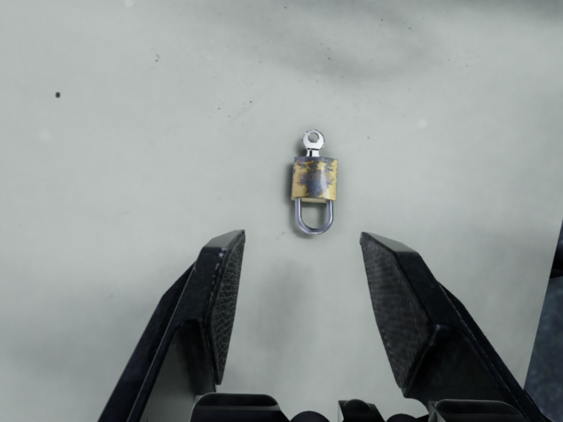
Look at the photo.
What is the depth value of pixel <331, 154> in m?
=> 0.162 meters
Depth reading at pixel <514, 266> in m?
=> 0.158 meters
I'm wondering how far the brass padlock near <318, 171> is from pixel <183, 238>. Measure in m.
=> 0.083 meters
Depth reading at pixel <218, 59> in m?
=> 0.167 meters
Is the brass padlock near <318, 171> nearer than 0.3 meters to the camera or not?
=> yes
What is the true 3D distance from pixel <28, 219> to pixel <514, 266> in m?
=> 0.275 meters
